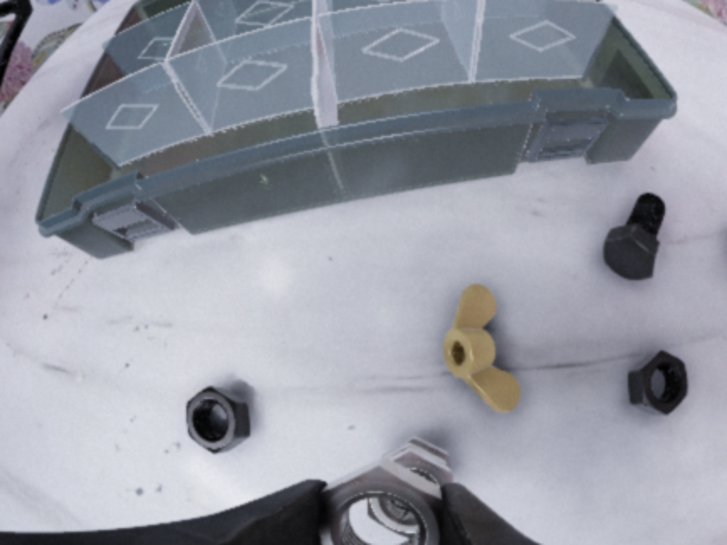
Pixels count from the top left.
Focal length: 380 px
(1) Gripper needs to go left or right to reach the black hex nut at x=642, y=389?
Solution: Pretty sure it's right.
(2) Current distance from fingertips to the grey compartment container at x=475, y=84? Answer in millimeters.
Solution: 193 mm away.
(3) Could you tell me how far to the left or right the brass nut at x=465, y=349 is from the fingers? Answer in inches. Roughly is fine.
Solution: Estimate: 1 in right.
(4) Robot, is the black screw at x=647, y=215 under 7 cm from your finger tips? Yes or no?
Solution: No.
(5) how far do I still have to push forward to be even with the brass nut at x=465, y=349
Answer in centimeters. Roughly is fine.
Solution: Estimated 6 cm.
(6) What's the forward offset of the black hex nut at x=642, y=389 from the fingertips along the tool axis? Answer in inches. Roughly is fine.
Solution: 2 in.
